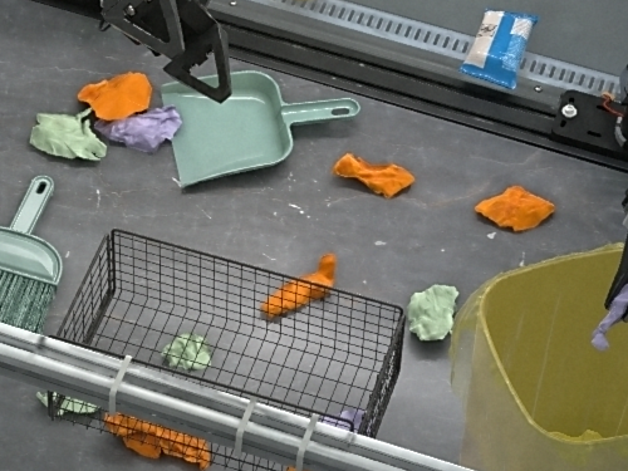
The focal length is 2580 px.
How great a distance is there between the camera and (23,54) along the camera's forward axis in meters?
2.809

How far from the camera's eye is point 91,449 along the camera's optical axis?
2.489 m

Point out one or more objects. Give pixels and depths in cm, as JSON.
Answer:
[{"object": "green dustpan", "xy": [254, 109], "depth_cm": 277.8}, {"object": "rounded orange paper scrap", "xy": [103, 97], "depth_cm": 275.4}, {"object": "black wire basket", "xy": [89, 335], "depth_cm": 219.9}]

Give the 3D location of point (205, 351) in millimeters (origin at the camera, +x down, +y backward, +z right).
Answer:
(115, -2564, -108)

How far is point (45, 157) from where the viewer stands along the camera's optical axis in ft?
8.918

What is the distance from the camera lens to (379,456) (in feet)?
6.580

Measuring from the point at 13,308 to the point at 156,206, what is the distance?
0.203 m

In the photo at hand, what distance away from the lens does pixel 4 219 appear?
2.662 m

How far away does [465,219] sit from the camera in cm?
270.4

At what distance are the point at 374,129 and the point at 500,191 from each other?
0.153m

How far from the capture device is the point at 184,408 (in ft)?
6.602

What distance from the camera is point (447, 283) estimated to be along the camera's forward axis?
2.649 m

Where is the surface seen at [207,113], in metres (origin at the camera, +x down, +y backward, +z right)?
(-0.131, -2.769, -0.114)

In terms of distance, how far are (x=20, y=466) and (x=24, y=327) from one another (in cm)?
16.7
